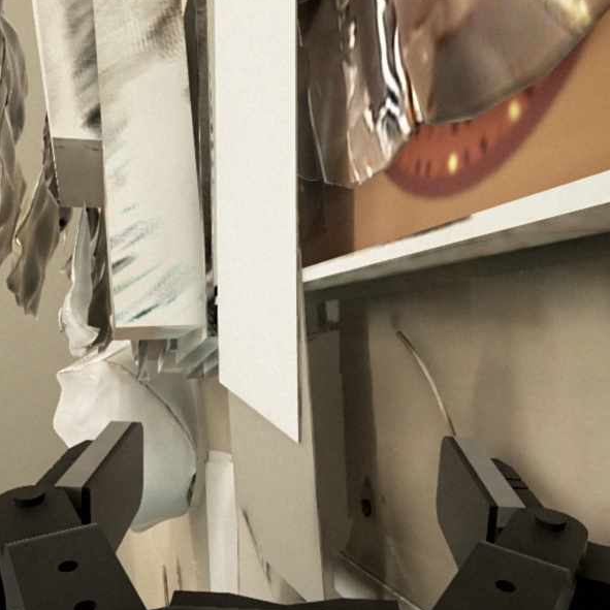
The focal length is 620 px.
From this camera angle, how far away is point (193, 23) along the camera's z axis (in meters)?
0.401

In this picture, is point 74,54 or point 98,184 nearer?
point 74,54

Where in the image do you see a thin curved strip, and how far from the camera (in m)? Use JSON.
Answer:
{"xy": [446, 417], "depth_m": 0.187}

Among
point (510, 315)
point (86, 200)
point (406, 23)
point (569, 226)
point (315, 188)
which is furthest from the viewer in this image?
point (86, 200)

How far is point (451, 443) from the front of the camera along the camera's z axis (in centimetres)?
14.1

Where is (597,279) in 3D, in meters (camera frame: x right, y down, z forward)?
(0.063, -0.006, 0.135)

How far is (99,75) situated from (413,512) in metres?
0.301

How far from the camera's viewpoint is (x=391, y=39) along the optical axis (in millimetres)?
201

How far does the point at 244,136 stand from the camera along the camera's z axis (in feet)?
0.901

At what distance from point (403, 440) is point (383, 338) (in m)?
0.038

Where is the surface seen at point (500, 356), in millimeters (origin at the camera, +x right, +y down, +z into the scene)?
(52, 14, 166)

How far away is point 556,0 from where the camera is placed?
128mm

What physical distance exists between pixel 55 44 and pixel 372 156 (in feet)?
0.829

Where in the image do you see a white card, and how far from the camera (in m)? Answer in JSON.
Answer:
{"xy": [270, 291], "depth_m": 0.242}

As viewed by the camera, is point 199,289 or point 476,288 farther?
point 199,289

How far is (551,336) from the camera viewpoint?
14.8cm

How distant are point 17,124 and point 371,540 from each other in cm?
37.0

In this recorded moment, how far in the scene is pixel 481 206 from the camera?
0.162 metres

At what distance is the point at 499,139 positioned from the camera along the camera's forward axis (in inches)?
6.09
